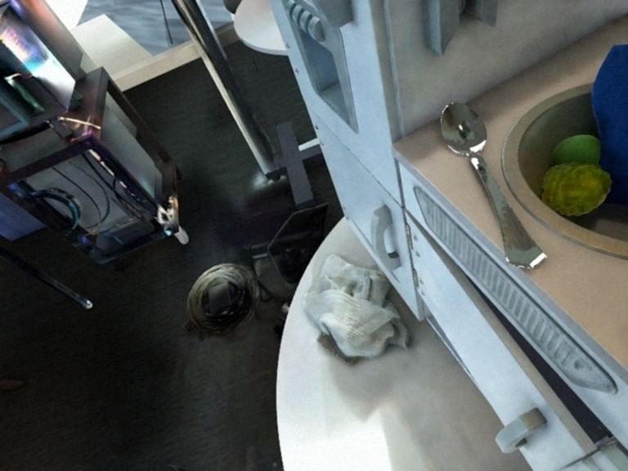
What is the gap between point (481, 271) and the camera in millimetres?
300

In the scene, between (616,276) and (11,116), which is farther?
(11,116)

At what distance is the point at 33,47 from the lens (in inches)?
54.37

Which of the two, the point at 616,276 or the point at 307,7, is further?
the point at 307,7

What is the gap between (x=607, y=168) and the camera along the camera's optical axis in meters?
0.288

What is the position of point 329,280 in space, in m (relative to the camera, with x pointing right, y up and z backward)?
(0.029, -0.087, -0.758)

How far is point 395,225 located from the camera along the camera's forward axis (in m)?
0.458

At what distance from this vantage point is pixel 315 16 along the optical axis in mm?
336

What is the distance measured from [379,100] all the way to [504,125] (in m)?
0.099

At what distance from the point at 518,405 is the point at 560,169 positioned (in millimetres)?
204

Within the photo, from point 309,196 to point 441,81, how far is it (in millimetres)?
1565

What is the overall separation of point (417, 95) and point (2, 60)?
5.012 feet

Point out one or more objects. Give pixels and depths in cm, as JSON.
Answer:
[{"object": "trolley", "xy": [62, 144], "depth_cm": 148.4}, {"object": "white cloth", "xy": [331, 305], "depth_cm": 71.5}, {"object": "toy lime", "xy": [592, 147], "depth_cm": 28.7}, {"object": "silver spoon", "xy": [466, 141], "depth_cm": 30.4}]

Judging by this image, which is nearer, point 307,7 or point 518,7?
point 518,7

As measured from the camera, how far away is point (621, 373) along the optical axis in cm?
19.5

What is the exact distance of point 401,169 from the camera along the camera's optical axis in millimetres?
347

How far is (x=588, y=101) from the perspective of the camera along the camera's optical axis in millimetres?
302

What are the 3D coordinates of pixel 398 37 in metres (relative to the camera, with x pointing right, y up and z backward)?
(0.057, 0.134, -0.262)
